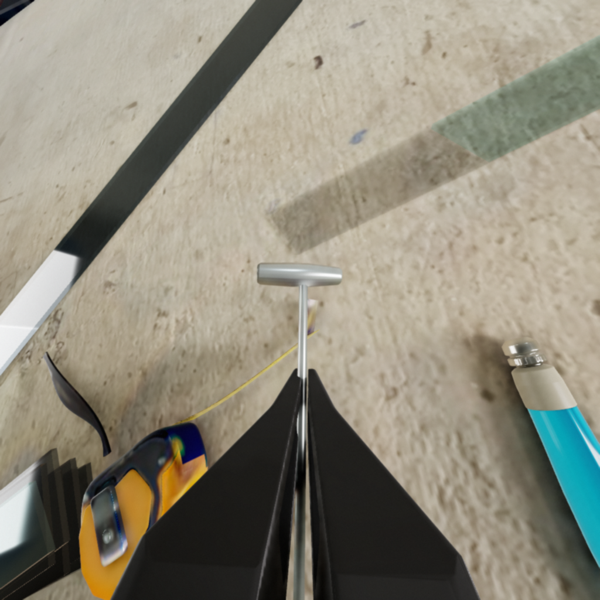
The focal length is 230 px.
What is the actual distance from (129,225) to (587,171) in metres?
0.379

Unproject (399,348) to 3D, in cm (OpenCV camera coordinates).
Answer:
(6.2, 3.0, 14.3)

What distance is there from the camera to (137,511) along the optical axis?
0.131m

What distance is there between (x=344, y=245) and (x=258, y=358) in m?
0.105

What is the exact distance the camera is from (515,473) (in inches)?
4.46

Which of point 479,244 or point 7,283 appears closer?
point 479,244

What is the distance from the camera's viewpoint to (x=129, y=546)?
0.417ft

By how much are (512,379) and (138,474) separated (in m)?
0.220

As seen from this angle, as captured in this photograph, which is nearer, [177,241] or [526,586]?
[526,586]

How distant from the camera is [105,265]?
24.8 centimetres

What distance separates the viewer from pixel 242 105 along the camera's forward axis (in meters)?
0.251

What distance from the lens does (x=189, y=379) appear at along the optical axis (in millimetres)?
181

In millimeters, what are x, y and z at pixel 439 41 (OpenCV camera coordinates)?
(119, -221, 196)

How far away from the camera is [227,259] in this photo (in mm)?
201

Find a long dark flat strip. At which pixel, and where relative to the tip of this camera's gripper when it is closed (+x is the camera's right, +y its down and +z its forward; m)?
(64,259), offset (-0.274, -0.084, 0.158)

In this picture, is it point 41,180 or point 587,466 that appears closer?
point 587,466

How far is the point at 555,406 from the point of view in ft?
0.334

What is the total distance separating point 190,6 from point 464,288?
0.558 meters
